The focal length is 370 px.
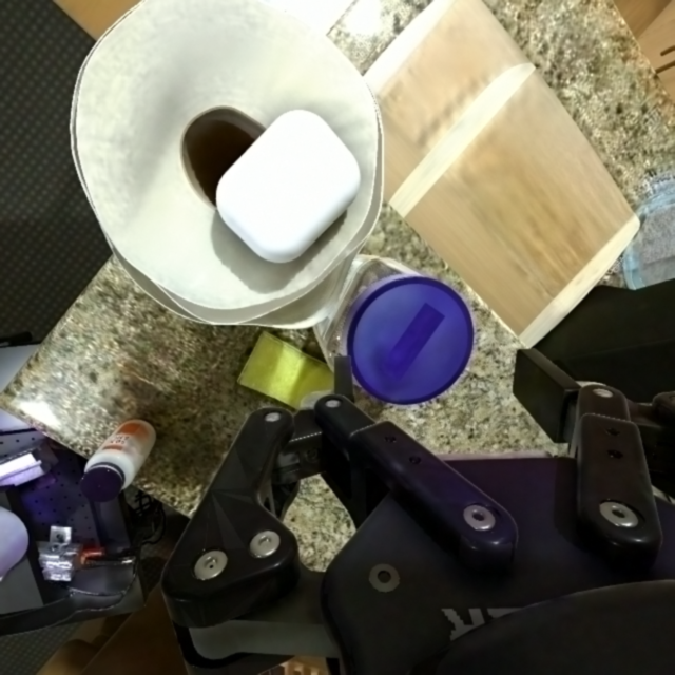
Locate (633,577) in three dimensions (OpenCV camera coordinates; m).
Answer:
(0.050, 0.040, 0.063)

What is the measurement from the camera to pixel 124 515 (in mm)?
745

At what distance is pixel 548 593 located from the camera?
2.40 inches

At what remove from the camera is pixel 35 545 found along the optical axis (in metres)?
0.67

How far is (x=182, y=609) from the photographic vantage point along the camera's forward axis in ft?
0.21

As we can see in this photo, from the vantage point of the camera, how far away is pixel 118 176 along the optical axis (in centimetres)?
15.9

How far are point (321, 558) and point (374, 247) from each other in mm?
464

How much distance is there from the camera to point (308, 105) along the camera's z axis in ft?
0.54

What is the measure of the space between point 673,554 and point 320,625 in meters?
0.06

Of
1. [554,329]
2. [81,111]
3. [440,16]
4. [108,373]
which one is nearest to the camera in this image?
[81,111]

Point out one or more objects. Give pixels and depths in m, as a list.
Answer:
- white pill bottle [113,455]: 0.389 m

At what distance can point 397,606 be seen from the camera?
60 mm

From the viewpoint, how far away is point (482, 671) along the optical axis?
3.7 cm

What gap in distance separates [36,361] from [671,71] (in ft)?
4.96

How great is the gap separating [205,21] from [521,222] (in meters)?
0.55

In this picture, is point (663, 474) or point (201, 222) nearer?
point (663, 474)

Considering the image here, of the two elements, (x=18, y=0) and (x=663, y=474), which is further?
(x=18, y=0)

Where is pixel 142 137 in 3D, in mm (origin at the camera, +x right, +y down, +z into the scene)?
(-83, -85, 158)
